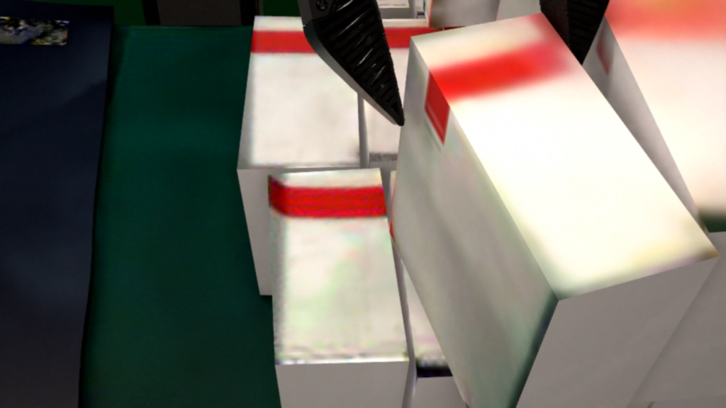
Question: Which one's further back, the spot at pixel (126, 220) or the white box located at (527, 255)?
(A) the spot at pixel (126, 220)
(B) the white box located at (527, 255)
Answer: (A) the spot at pixel (126, 220)

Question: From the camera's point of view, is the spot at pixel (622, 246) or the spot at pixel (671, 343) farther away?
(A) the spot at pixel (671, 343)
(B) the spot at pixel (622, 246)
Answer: (A) the spot at pixel (671, 343)

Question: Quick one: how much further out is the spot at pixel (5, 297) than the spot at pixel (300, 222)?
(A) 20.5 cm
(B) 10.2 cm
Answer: (B) 10.2 cm

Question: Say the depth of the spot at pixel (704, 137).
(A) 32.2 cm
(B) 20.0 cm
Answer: (A) 32.2 cm

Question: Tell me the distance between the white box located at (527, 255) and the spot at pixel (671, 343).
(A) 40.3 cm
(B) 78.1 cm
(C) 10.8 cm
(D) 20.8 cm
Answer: (C) 10.8 cm

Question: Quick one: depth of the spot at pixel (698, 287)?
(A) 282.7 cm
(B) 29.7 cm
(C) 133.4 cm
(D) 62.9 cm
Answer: (B) 29.7 cm

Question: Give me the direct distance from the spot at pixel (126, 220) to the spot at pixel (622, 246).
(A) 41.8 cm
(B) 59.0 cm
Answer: (A) 41.8 cm

